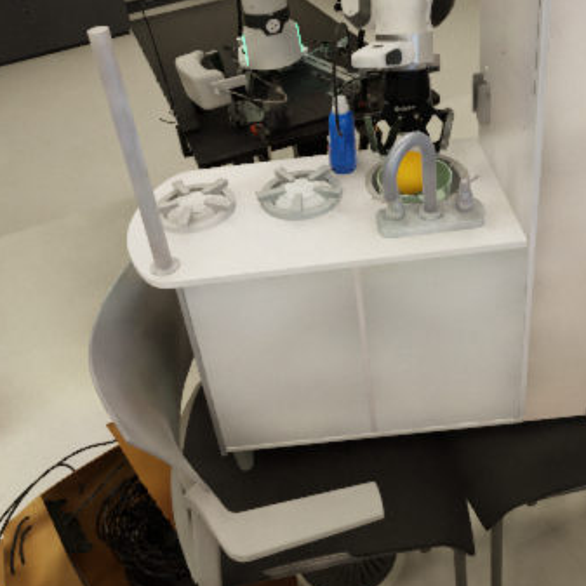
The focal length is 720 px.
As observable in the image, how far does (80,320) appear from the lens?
2411 mm

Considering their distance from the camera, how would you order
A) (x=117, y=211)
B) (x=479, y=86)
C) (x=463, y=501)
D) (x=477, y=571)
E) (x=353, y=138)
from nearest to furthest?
1. (x=479, y=86)
2. (x=353, y=138)
3. (x=463, y=501)
4. (x=477, y=571)
5. (x=117, y=211)

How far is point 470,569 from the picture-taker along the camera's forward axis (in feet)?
5.244

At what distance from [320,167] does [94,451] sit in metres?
1.181

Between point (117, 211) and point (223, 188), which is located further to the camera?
point (117, 211)

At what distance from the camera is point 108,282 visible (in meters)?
2.549

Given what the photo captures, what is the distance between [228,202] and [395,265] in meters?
0.281

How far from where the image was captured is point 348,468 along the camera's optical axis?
129.2 centimetres

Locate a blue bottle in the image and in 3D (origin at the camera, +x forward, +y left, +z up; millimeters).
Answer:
[346, 146], at (1141, -87, 237)

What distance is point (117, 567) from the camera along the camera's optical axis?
172.4 centimetres

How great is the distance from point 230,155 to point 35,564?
87.2 centimetres

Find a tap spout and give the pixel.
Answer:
[399,150]

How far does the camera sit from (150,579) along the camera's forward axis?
56.30 inches

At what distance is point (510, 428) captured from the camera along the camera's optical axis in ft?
4.218

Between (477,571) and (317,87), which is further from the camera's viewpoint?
(317,87)

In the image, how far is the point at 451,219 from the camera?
1.015 metres

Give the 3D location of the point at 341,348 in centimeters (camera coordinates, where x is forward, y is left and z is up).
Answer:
(111.5, -7.4, -8.1)

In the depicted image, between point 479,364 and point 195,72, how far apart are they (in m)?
0.940

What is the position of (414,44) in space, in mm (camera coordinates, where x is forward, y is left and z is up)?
(1015, -179, 365)
